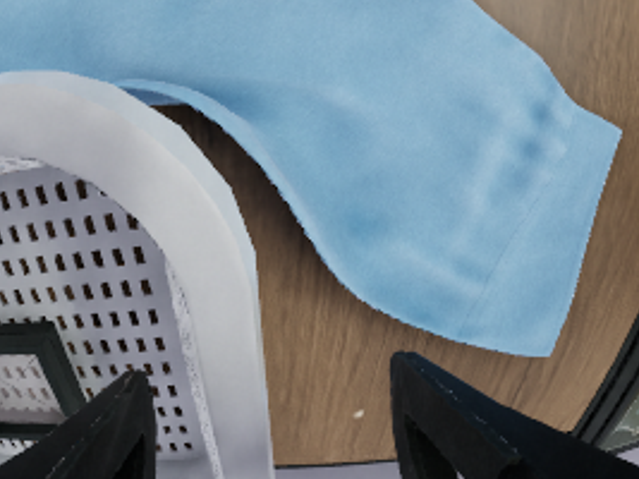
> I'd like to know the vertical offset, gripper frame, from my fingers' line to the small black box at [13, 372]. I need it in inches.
down 2.9 inches
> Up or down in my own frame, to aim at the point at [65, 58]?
up
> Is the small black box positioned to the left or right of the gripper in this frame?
left
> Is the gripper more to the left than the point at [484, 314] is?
yes
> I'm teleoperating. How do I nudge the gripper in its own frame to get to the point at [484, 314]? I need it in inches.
right 4.4 inches; down 2.0 inches; forward 3.7 inches
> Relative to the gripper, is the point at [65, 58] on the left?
yes
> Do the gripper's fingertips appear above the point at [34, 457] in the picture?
yes
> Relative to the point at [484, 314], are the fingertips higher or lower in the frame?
lower
